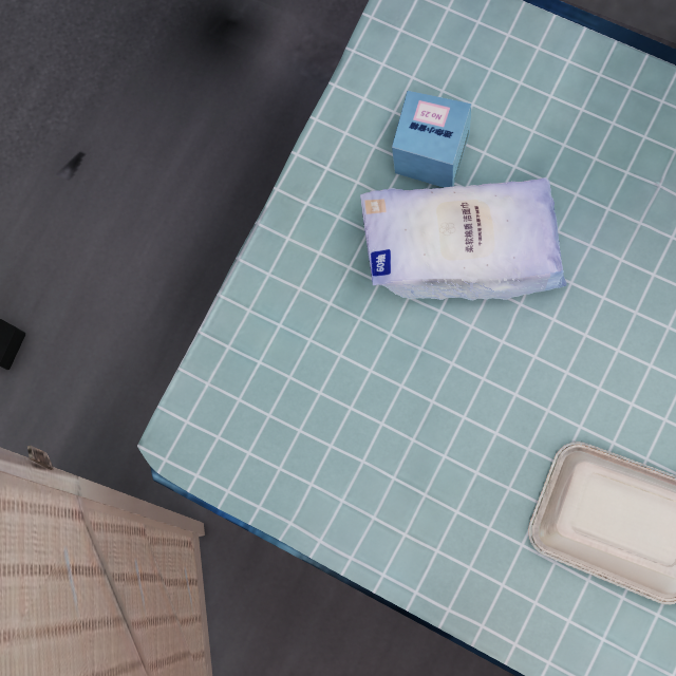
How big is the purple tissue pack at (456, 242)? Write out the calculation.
Actual size ≈ 20.1 cm
Edge pixels: (367, 249), (558, 236)
Apparent size = sqrt((558 - 367)^2 + (249 - 236)^2) = 191 px
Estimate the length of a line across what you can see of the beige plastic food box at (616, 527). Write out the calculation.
Actual size ≈ 12.3 cm
Edge pixels: (599, 574), (640, 466)
Apparent size = sqrt((640 - 599)^2 + (574 - 466)^2) = 116 px
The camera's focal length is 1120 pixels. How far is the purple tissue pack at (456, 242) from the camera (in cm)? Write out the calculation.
Depth = focal length * actual size / apparent size = 1120 * 20.1 / 191 = 117.9 cm
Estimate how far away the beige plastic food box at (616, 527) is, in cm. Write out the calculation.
Depth = focal length * actual size / apparent size = 1120 * 12.3 / 116 = 118.8 cm
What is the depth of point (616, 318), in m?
1.249
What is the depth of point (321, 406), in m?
1.264
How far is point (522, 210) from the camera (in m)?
1.180
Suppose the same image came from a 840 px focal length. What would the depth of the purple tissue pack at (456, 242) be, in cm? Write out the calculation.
Depth = focal length * actual size / apparent size = 840 * 20.1 / 191 = 88.4 cm
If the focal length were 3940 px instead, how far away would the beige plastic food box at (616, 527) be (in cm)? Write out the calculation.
Depth = focal length * actual size / apparent size = 3940 * 12.3 / 116 = 417.8 cm
